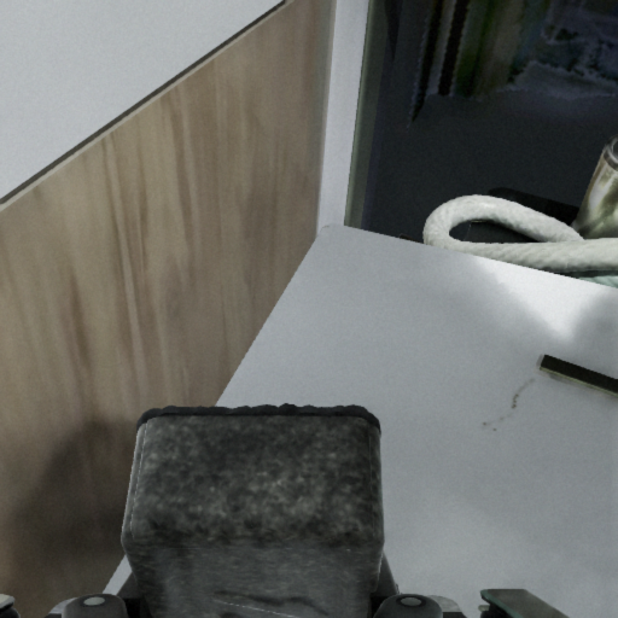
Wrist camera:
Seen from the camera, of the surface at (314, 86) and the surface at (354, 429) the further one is the surface at (314, 86).
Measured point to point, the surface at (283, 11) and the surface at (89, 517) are 650 millimeters apart.
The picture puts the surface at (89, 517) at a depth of 900 millimeters.
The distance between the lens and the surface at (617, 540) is 287 millimeters.
